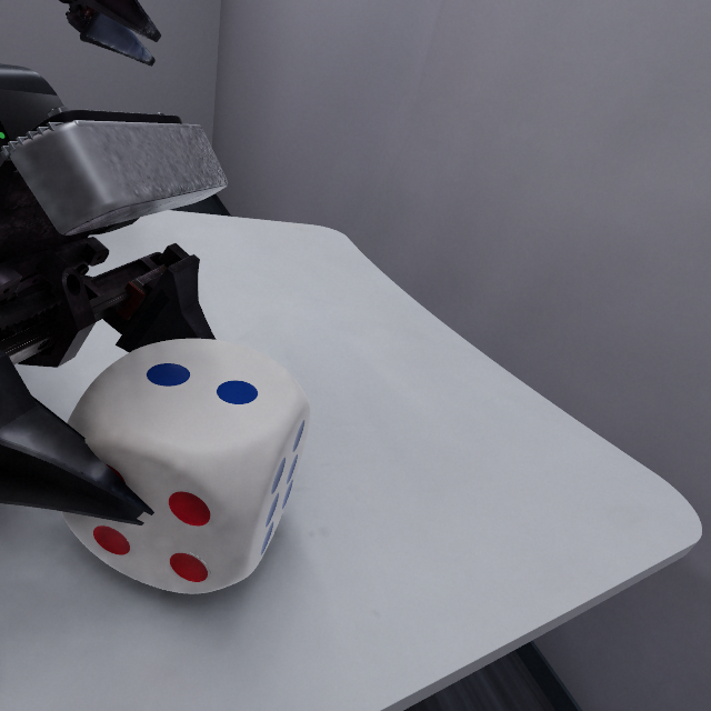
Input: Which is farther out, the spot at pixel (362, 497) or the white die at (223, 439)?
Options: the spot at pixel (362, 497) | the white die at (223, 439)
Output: the spot at pixel (362, 497)
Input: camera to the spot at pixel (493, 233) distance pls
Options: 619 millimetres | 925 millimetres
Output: 925 millimetres
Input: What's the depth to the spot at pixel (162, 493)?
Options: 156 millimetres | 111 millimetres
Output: 156 millimetres
